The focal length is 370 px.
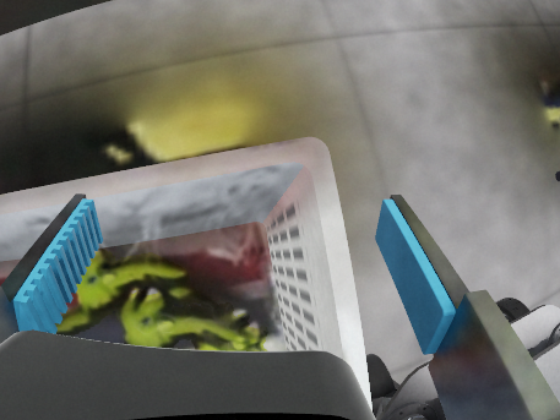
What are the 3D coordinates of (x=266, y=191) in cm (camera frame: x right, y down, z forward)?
(-1.7, -2.3, 47.2)

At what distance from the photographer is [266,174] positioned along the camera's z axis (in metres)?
0.38

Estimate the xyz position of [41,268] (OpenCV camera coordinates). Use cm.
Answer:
(-5.8, 1.6, 7.7)

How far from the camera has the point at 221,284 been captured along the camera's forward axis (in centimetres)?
72.6

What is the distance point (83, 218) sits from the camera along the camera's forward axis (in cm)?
9.9

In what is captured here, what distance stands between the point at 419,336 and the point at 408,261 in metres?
0.02

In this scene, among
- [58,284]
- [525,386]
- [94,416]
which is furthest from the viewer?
[58,284]

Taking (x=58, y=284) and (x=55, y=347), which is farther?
(x=58, y=284)

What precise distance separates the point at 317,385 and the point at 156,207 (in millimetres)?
439

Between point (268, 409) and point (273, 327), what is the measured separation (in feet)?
2.45

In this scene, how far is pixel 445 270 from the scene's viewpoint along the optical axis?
8.4 centimetres

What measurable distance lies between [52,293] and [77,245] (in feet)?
0.06

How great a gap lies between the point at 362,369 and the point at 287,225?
0.779 ft

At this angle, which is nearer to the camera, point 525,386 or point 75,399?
point 75,399

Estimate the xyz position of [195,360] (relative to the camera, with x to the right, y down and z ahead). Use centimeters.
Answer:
(-0.5, 0.9, 2.0)

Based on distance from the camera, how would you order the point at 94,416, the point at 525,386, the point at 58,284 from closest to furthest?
1. the point at 94,416
2. the point at 525,386
3. the point at 58,284

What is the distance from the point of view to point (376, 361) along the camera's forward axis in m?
0.64

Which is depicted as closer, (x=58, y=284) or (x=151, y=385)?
(x=151, y=385)

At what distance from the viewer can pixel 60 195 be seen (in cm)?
32.8

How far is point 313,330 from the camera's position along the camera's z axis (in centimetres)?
45.7

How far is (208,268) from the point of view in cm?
72.7

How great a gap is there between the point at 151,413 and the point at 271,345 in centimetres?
75.6

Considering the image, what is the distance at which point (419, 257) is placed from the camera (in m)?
0.09
